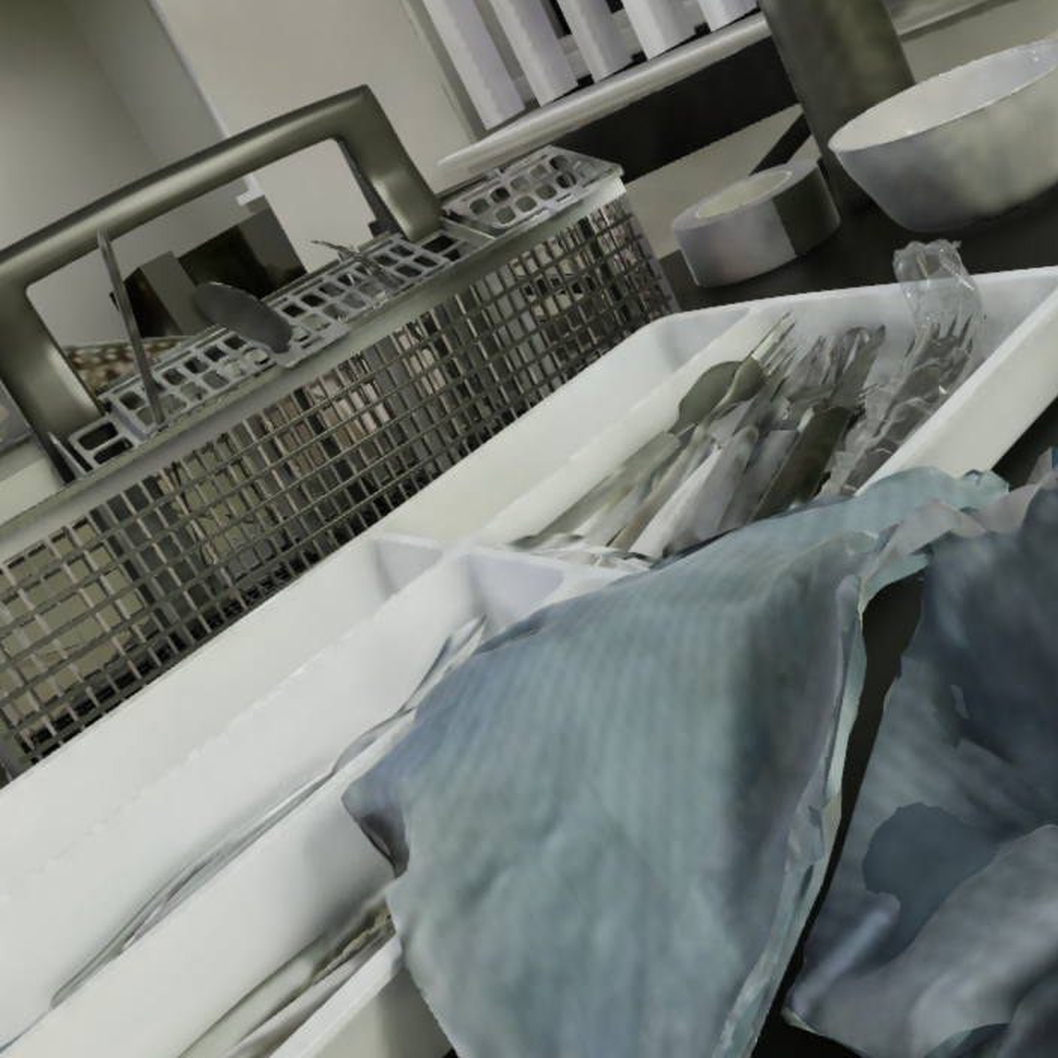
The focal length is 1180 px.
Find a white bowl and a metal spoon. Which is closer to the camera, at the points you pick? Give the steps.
White bowl: at (1009, 130), depth ≈ 68.6 cm
Metal spoon: at (252, 322), depth ≈ 61.7 cm
Depths: 61.7 < 68.6
Closer: metal spoon
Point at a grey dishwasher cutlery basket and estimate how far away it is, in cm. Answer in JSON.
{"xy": [50, 446], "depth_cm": 61.9}
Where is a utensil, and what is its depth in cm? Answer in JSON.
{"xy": [541, 544], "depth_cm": 51.8}
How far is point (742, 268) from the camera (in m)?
0.867
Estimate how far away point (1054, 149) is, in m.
0.707
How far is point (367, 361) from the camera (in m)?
0.641
